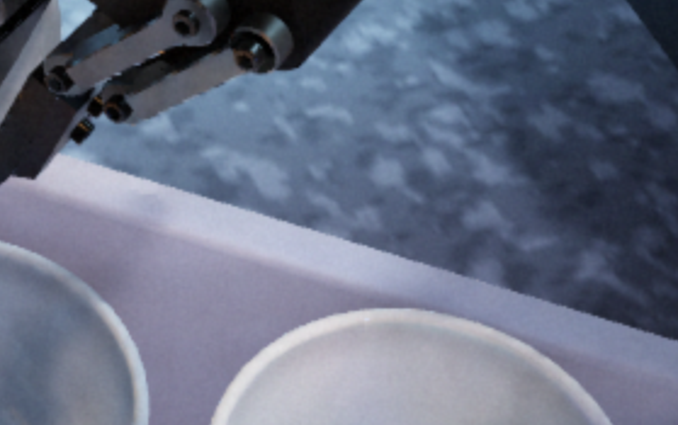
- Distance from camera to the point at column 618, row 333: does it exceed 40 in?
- Nope
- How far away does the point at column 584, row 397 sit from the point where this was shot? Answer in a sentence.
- The depth is 25.1 in.
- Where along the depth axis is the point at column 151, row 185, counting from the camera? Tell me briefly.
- About 26.9 in.
